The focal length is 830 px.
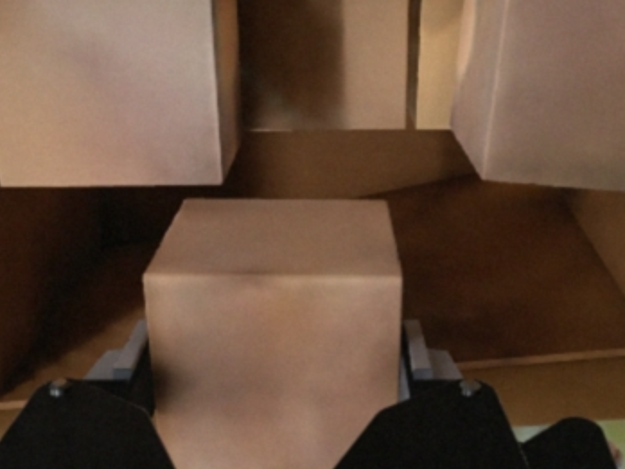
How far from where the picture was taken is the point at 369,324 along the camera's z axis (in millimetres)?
184

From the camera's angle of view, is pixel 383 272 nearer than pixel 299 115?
Yes

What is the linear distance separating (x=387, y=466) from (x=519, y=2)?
123 millimetres

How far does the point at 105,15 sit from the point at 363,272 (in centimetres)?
9.3

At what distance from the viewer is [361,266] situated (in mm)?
185

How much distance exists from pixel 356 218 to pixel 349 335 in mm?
42

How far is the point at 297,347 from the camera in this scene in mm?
187

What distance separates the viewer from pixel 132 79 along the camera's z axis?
8.45 inches

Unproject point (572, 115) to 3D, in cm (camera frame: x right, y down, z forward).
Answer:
(6.7, -3.1, 21.2)

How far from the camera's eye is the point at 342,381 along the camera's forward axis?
0.621ft

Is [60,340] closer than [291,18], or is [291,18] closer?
[291,18]

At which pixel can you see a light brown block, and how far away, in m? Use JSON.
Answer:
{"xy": [241, 353], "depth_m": 0.187}

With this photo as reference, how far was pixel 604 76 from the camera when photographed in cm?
20.9

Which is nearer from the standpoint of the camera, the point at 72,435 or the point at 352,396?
the point at 72,435

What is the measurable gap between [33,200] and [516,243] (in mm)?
181

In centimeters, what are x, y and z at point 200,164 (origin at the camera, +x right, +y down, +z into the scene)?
(-3.0, -1.9, 22.2)

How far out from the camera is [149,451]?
0.462 feet

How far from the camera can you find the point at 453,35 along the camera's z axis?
10.34 inches
